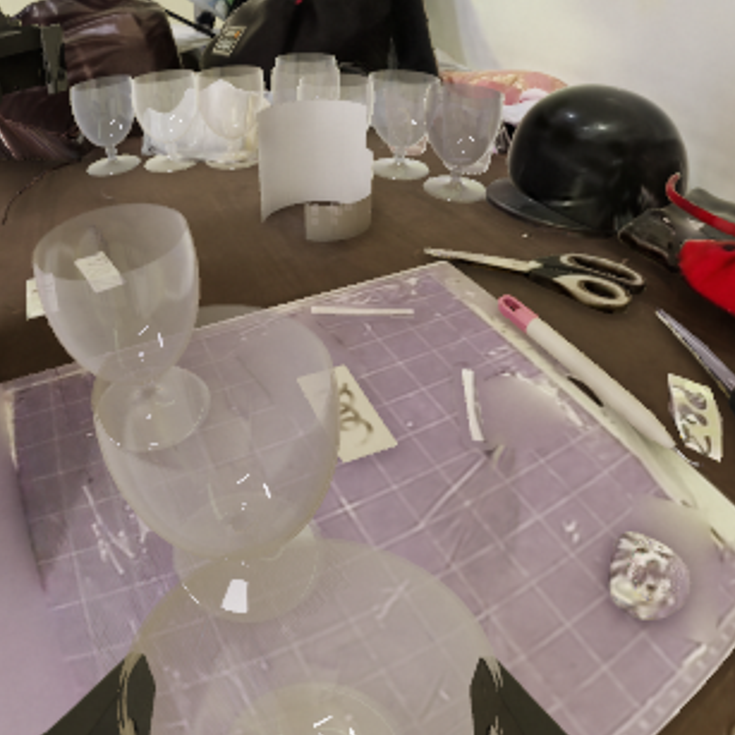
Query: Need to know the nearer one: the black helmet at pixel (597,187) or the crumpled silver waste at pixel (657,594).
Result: The crumpled silver waste
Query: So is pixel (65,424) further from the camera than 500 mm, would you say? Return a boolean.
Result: False
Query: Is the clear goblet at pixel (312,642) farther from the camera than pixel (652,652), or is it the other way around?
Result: Pixel (652,652)
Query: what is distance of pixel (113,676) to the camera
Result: ~88 mm
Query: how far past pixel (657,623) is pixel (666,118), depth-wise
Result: ~261 mm
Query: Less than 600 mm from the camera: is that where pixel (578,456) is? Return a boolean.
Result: True
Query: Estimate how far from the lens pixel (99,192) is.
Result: ~510 mm
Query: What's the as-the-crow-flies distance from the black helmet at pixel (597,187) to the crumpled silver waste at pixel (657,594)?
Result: ~365 mm
